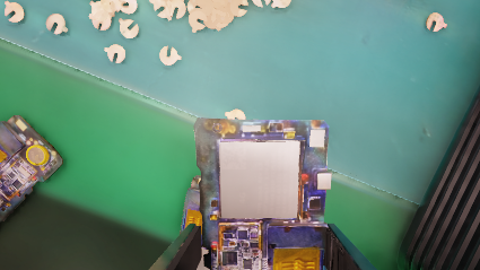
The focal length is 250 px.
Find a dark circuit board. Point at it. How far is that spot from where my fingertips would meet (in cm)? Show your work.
Where the fingertips would meet: at (261, 241), depth ≈ 14.0 cm
Dark circuit board: at (275, 243), depth ≈ 13.3 cm
Forward = object depth − fingertip depth = 13.3 − 14.0 = -0.7 cm
Right of the fingertips ≈ 0.7 cm
Down from the fingertips ≈ -0.1 cm
Total distance = √(forward² + right² + down²) = √((-0.7)² + 0.7² + (-0.1)²) = 1.0 cm
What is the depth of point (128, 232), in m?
0.273
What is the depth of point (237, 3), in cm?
24.0
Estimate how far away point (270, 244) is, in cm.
13.3
